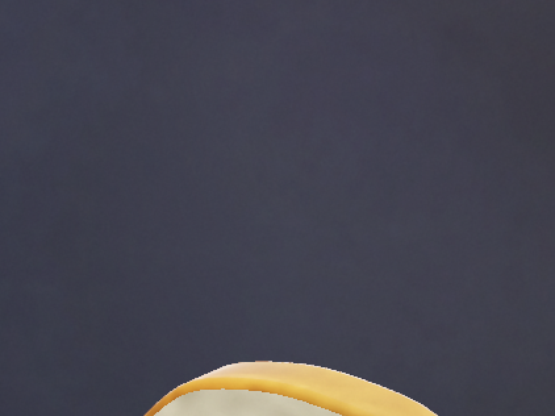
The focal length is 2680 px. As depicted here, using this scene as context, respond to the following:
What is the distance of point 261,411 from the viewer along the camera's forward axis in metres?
0.537

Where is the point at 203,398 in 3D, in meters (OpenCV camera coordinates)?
(-0.015, 0.039, 0.547)

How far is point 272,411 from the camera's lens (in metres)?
0.535

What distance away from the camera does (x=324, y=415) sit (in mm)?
527

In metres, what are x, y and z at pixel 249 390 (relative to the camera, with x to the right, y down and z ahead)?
(-0.006, 0.037, 0.538)

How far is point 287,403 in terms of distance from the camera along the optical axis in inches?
20.96

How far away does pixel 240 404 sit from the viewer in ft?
1.774

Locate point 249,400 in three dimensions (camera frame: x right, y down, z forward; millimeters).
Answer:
(-6, 39, 539)

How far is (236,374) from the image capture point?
1.787 feet

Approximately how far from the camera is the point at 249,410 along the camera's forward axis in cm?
53.9

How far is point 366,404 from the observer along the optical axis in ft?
1.723

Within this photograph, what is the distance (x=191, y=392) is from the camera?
54.9cm
